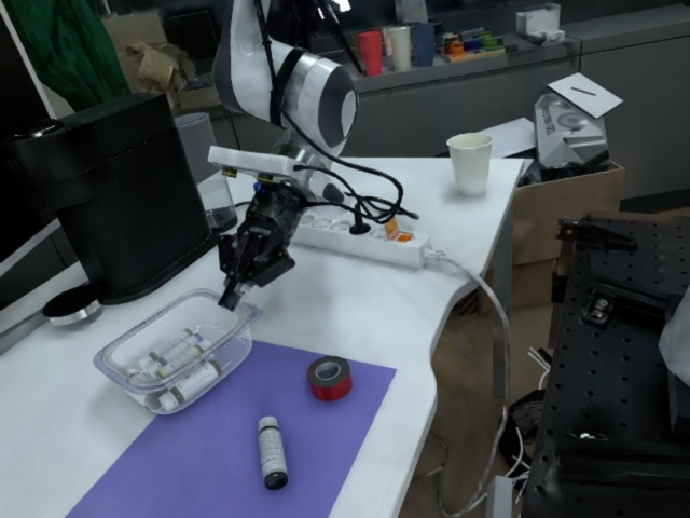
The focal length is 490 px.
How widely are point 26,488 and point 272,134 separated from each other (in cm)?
158.8

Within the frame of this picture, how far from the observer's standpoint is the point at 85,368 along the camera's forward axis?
0.699 m

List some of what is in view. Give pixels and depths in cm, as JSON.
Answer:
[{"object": "black coffee machine", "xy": [156, 215], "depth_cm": 85.8}, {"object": "white power cable", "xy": [507, 323], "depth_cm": 73.2}, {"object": "tripod", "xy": [300, 5], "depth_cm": 181.4}, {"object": "white power strip", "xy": [395, 244], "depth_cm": 78.8}, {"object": "white vial", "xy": [268, 432], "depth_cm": 51.6}, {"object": "transparent container", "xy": [146, 359], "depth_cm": 59.9}]

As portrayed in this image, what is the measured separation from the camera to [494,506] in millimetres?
1068

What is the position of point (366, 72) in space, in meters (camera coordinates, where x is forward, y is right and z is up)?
(1.934, 0.084, 0.740)

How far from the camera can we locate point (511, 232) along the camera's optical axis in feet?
3.802

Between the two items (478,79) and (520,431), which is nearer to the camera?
(520,431)

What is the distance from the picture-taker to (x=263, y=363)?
647 millimetres

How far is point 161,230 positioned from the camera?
87.0 centimetres

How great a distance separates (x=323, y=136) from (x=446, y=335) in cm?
126.2

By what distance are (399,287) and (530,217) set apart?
0.994m

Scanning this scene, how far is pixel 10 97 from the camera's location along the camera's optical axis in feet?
2.688

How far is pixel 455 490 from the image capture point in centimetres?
123.6

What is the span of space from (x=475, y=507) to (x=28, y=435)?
1.003 metres

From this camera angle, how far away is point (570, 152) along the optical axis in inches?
62.05

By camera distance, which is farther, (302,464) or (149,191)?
(149,191)

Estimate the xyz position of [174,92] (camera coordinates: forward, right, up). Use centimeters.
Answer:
(197.7, -69.5, 67.8)

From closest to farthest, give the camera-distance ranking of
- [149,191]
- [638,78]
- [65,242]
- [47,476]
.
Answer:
[47,476]
[149,191]
[638,78]
[65,242]
